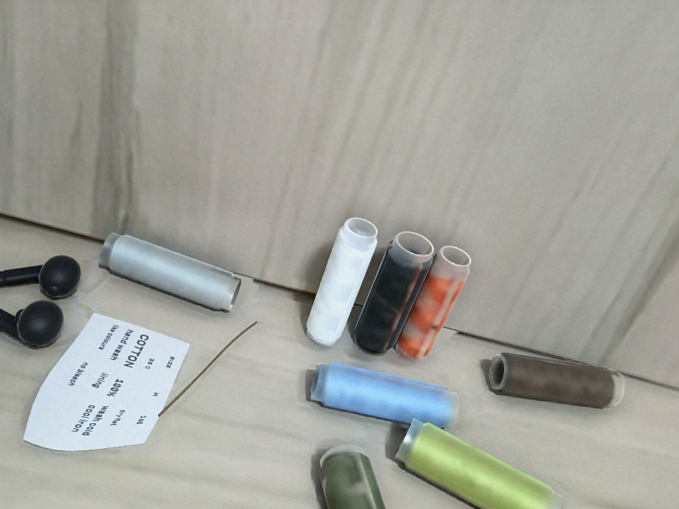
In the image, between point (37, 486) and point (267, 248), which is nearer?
point (37, 486)

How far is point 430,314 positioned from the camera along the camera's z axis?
30.3cm

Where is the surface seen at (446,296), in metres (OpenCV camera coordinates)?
(0.046, 0.018, 0.297)

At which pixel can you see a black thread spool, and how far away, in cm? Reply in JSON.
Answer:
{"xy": [414, 255], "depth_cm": 28.4}

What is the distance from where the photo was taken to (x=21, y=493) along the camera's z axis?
221 millimetres

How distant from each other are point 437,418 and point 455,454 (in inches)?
0.94

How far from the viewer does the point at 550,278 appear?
1.074 feet

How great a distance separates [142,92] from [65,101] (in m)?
0.034

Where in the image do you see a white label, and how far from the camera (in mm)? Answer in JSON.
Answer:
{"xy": [132, 389], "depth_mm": 265}

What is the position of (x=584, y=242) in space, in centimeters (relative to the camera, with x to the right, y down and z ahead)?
(11.1, -0.5, 31.5)

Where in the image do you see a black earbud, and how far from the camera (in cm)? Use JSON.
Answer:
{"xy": [40, 318], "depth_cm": 26.0}

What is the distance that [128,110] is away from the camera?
0.289 m

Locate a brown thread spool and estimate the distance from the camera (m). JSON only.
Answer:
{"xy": [546, 376], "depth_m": 0.314}

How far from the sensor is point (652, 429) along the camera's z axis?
33.3cm

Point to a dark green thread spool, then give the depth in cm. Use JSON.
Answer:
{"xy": [349, 482], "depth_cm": 23.7}

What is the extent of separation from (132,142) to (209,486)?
147 millimetres

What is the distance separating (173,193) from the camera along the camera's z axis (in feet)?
1.023

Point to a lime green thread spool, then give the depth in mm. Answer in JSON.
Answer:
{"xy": [462, 476], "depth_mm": 257}

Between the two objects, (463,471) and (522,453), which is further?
(522,453)

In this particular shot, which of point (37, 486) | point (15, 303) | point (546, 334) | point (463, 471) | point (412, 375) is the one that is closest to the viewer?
point (37, 486)

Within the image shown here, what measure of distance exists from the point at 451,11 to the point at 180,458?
0.626ft

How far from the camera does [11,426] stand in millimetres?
239

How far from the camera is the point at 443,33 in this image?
0.263m
